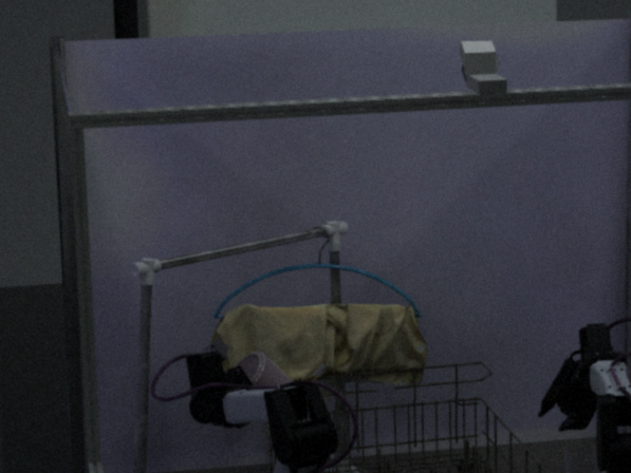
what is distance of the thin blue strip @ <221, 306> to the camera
about 3.91 m
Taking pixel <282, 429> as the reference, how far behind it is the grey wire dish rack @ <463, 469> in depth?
about 0.74 m
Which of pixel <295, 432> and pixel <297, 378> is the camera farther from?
pixel <297, 378>
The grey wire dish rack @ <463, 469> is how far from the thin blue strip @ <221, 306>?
about 0.59 m
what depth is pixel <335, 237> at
about 3.91 m
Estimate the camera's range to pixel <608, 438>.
about 3.24 m
